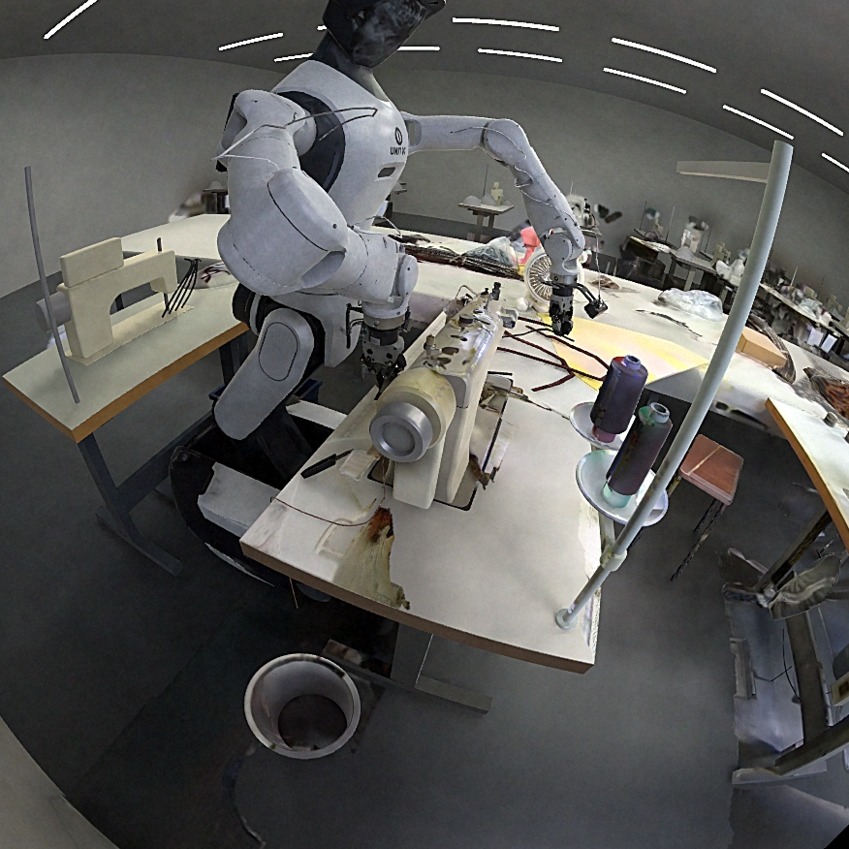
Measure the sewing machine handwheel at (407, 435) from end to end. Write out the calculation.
Physical span ~ 7.7 cm
Opposite edges: (373, 418), (428, 445)
Span in pixels = sqrt((428 - 373)**2 + (445 - 418)**2) = 61 px
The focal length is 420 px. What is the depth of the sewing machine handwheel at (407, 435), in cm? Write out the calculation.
Depth = focal length * physical span / span in pixels = 420 * 7.7 / 61 = 53.0 cm
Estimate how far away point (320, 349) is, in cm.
94.0
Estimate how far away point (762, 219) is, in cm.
20.6
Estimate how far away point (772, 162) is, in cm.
18.2
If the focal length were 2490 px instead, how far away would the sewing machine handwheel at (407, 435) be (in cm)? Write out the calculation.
Depth = focal length * physical span / span in pixels = 2490 * 7.7 / 61 = 314.3 cm
